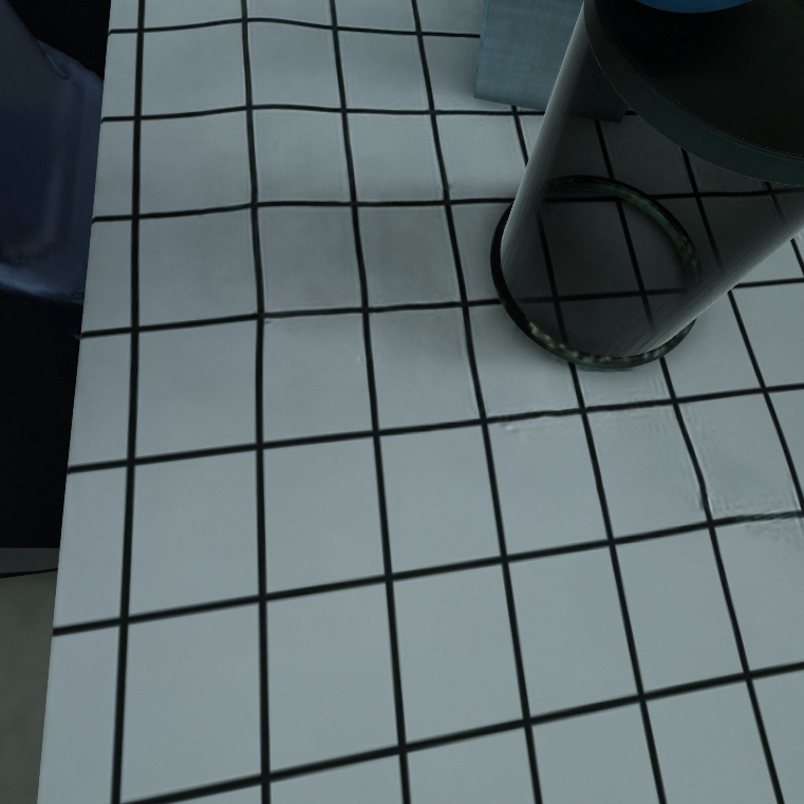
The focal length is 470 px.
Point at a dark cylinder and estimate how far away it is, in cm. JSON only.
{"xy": [729, 148], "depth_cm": 9.1}
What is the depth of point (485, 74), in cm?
20.7
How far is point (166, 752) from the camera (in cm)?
13.5
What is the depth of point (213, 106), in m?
0.199
